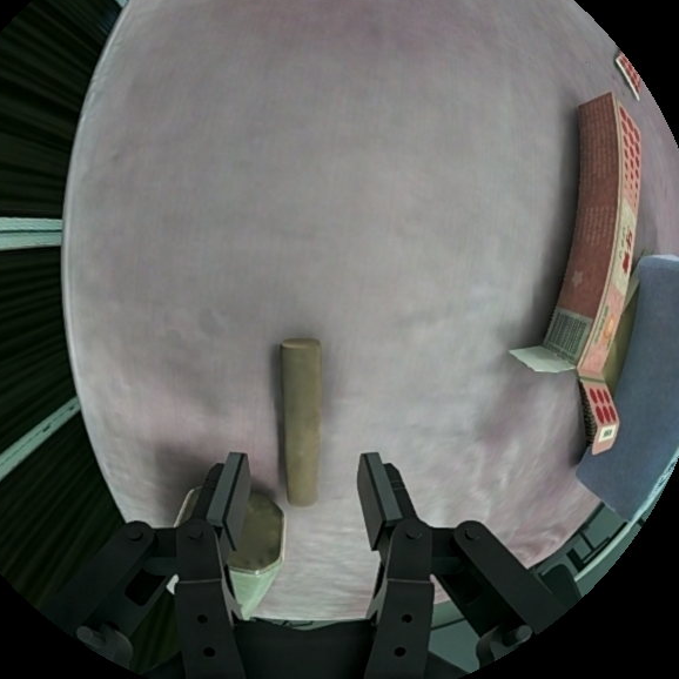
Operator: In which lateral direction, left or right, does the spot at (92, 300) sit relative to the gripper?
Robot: Left
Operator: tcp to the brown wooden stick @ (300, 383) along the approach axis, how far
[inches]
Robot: ~0.8 inches
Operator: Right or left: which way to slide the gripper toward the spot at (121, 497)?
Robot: Left
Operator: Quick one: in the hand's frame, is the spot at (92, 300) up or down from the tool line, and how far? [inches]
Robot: Up by 2.6 inches
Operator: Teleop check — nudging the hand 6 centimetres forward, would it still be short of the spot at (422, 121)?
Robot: No
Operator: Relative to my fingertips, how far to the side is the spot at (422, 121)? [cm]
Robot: Right by 5.5 centimetres
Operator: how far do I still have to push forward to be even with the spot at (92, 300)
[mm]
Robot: ~34 millimetres
